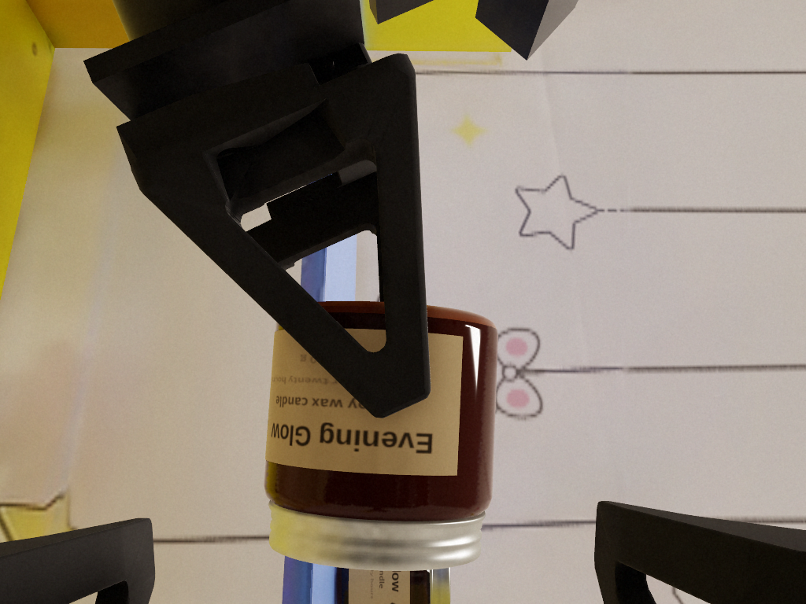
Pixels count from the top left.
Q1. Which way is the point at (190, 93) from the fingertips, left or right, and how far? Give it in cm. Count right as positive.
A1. -4.9

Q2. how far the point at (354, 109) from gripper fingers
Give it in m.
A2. 0.093

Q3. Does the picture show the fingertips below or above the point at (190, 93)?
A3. below

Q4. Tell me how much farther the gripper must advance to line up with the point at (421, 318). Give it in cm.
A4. 3.4

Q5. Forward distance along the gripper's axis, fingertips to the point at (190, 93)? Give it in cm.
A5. 6.2

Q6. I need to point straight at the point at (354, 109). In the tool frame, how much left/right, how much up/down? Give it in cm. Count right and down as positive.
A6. (-0.5, -8.6)

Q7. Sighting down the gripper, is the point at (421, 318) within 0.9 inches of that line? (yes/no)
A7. no

